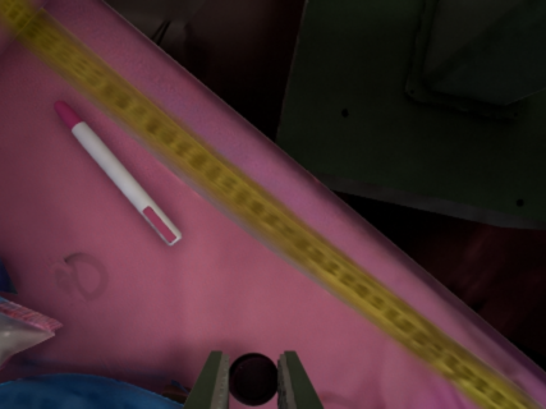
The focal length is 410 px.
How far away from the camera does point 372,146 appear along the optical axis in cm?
65.3

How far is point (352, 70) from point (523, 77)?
9.09 inches

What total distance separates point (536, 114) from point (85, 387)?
0.73m

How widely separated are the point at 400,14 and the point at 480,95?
0.18 meters

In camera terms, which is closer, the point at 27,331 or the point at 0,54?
the point at 27,331

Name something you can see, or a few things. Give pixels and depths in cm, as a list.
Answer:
- black button (247,386): 16.4 cm

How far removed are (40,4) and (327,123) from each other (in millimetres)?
487

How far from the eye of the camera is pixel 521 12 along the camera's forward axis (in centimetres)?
41.4

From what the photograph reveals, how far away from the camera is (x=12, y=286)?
20.8 centimetres

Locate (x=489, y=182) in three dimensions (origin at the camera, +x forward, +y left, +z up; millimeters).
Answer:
(662, -340, 35)

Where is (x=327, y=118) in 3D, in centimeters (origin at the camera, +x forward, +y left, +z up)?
(65.0, -8.6, 13.6)

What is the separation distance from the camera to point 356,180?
658 mm

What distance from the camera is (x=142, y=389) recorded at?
20.6 cm

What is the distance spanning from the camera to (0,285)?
0.20 metres

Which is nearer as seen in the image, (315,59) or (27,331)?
(27,331)

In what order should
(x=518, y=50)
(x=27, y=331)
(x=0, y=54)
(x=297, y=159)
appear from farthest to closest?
(x=297, y=159)
(x=518, y=50)
(x=0, y=54)
(x=27, y=331)

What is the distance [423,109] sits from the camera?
658 millimetres

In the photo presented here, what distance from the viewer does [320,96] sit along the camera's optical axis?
650 mm
